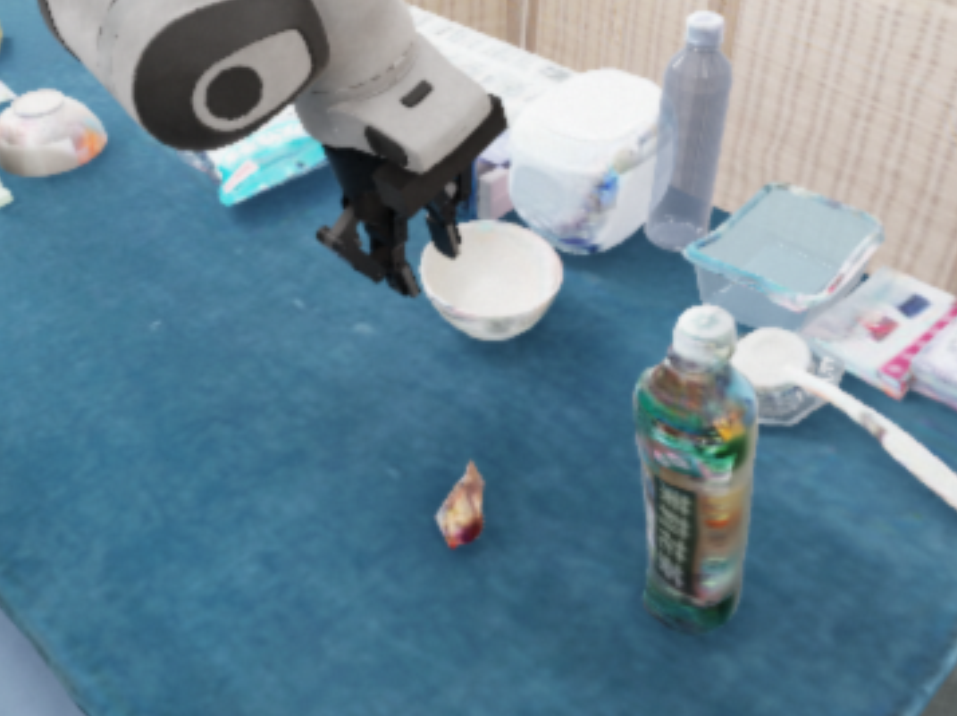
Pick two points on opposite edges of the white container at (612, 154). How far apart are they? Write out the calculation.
Physical size ≈ 16.7 cm
Edge pixels: (574, 254), (588, 72)
Apparent size = √((588 - 574)² + (254 - 72)²) = 183 px
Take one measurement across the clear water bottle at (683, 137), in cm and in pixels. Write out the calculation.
Physical size ≈ 5.3 cm
Edge pixels: (657, 134), (721, 142)
Apparent size = √((721 - 657)² + (142 - 134)²) = 64 px
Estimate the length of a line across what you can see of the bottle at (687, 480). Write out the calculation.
Physical size ≈ 6.0 cm
Edge pixels: (643, 480), (753, 480)
Apparent size = 753 - 643 = 110 px
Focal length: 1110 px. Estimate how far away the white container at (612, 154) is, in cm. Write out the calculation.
Distance = focal length · physical size / apparent size = 1110 · 16.7 / 183 = 101.3 cm
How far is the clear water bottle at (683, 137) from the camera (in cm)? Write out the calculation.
Distance = focal length · physical size / apparent size = 1110 · 5.3 / 64 = 91.9 cm
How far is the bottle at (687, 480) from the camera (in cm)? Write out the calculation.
Distance = focal length · physical size / apparent size = 1110 · 6.0 / 110 = 60.5 cm
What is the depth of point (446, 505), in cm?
76.4
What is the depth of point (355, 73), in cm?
64.0
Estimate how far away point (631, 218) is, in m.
0.98
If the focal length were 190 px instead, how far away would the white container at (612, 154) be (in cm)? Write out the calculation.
Distance = focal length · physical size / apparent size = 190 · 16.7 / 183 = 17.3 cm
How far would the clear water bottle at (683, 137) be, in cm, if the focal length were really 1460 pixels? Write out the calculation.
Distance = focal length · physical size / apparent size = 1460 · 5.3 / 64 = 120.9 cm
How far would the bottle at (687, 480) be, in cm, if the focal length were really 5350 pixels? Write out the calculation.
Distance = focal length · physical size / apparent size = 5350 · 6.0 / 110 = 291.8 cm
